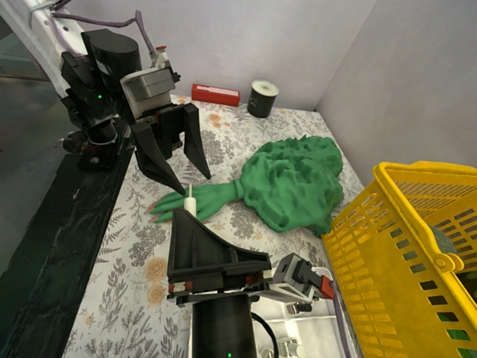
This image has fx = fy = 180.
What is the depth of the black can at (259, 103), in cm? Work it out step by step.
Physical size ≈ 9.8 cm
Opposite edges: (248, 100), (272, 107)
Size in pixels = √((272 − 248)² + (107 − 100)²) = 25 px
Distance from the camera = focal length × physical size ÷ size in pixels = 180 × 9.8 ÷ 25 = 70.6 cm
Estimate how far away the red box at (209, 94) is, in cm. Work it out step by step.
Physical size ≈ 18.3 cm
Opposite edges: (191, 91), (239, 99)
Size in pixels = √((239 − 191)² + (99 − 91)²) = 49 px
Distance from the camera = focal length × physical size ÷ size in pixels = 180 × 18.3 ÷ 49 = 67.2 cm
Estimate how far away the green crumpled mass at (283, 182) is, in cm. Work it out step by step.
Physical size ≈ 28.3 cm
Opposite edges: (232, 179), (342, 186)
Size in pixels = √((342 − 232)² + (186 − 179)²) = 110 px
Distance from the camera = focal length × physical size ÷ size in pixels = 180 × 28.3 ÷ 110 = 46.3 cm
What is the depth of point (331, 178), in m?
0.49
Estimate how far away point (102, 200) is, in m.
0.41
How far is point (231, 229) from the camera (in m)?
0.42
